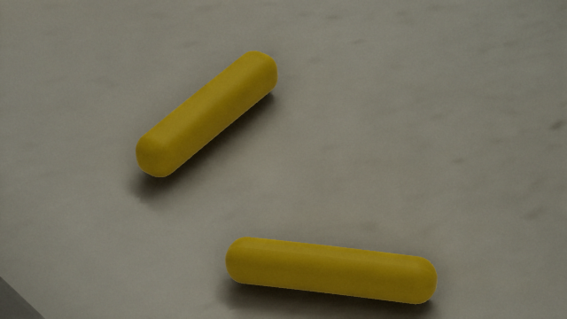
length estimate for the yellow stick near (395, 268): 0.05 metres
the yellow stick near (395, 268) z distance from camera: 0.55 metres
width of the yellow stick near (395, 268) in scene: 0.01 metres
